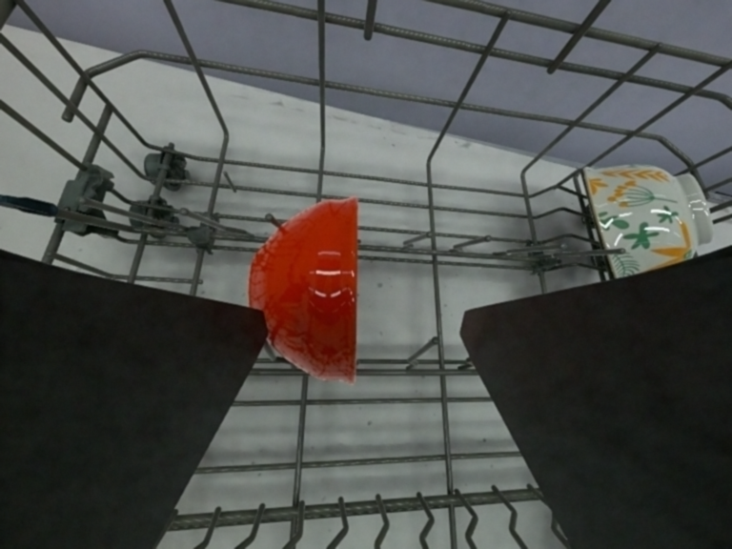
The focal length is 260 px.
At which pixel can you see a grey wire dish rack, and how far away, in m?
(81, 210), 0.157 m

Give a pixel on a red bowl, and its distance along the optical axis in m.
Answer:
(289, 278), 0.115 m

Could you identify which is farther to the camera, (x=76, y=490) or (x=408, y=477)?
(x=408, y=477)

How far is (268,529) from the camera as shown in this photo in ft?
0.64

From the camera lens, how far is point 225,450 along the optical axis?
203mm

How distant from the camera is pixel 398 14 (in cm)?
23.9

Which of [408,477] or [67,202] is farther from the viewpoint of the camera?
[408,477]

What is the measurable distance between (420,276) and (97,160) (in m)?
0.34

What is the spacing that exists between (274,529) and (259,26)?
451 mm

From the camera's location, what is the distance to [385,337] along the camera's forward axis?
0.25m

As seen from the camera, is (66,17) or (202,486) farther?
(66,17)

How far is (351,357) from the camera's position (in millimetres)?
115

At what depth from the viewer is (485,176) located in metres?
0.32

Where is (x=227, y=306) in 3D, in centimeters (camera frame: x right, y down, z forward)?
(-3.8, 0.9, 7.1)

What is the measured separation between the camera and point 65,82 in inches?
10.44

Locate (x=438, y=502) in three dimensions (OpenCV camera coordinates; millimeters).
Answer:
(50, 156, 176)

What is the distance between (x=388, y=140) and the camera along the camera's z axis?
311 millimetres

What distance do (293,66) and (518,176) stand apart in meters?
0.30

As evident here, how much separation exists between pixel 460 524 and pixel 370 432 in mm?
105
